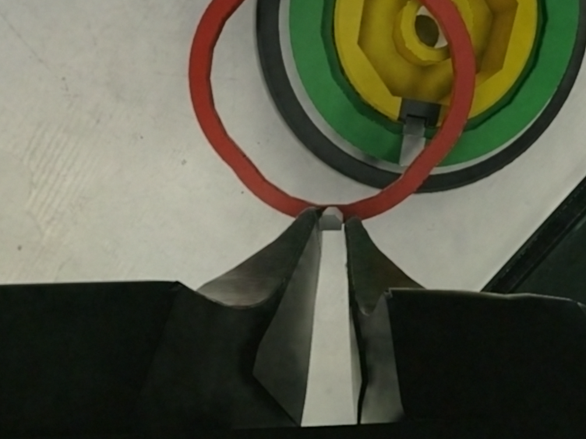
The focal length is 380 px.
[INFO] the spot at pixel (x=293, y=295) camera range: 9 centimetres.
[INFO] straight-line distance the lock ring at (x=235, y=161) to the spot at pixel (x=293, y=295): 8 centimetres.
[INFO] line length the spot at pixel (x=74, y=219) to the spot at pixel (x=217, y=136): 16 centimetres.
